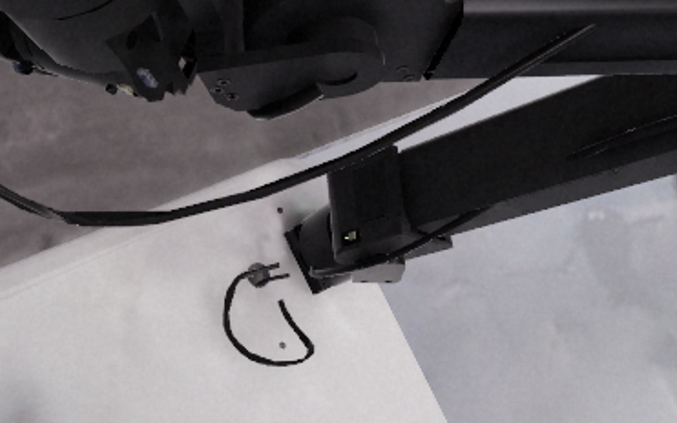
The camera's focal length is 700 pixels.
The surface at (x=35, y=37) is at a depth of 20.0 centimetres.
The actual distance between the surface at (x=137, y=296) and the surface at (x=300, y=119) is close to 21.6 centimetres.
Comparing how far the surface at (x=300, y=119) and the surface at (x=35, y=340) are from the camera, the farther is the surface at (x=300, y=119).
